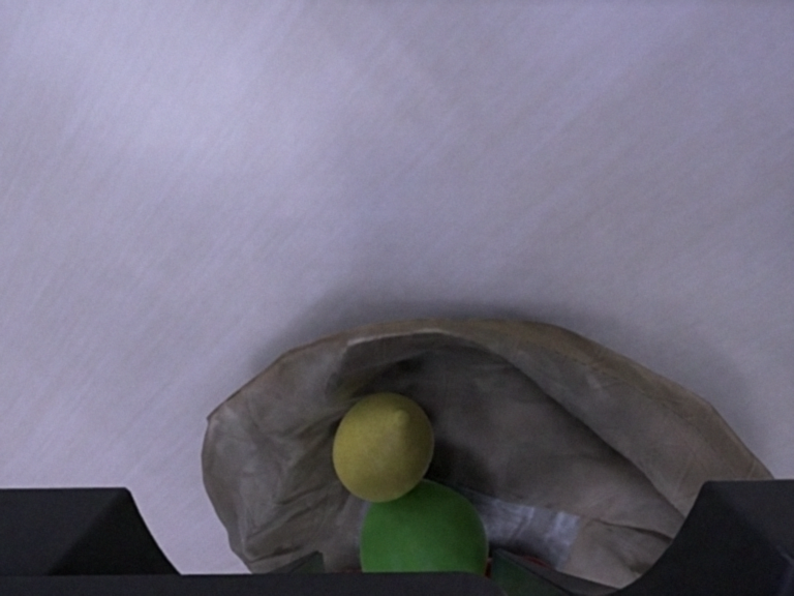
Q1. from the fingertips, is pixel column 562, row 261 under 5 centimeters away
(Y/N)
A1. N.

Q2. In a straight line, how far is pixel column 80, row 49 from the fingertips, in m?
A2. 0.197 meters.

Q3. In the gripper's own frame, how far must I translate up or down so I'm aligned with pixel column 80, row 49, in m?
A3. 0.159 meters up.

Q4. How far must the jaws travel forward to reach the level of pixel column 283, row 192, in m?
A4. 0.039 meters.

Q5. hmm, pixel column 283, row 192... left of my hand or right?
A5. Left.

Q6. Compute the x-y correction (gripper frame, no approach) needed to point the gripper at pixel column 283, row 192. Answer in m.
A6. 0.041 meters left / 0.115 meters up.

